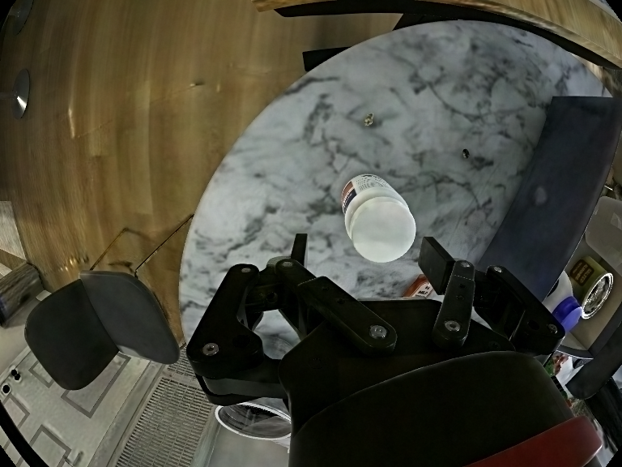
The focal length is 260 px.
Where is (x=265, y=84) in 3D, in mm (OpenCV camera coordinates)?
(-175, -568, 868)

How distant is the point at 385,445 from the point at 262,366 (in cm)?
5.2

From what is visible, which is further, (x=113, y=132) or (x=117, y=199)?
(x=117, y=199)

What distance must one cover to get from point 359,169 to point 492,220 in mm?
176

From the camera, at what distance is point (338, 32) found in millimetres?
769

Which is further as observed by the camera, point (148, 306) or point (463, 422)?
point (148, 306)

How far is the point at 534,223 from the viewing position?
0.660 ft

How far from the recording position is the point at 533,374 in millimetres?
31

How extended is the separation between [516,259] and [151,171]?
51.23 inches

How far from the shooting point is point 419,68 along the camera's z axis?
0.205 metres

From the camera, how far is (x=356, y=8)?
8.39 inches

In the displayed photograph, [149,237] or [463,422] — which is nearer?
[463,422]

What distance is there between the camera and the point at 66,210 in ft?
3.768

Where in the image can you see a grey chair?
(92, 321)

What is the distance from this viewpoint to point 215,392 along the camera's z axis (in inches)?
2.73

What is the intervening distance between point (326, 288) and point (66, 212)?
192.8cm

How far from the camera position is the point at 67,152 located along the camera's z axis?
999 millimetres

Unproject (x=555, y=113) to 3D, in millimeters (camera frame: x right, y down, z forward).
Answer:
(289, -142, 183)
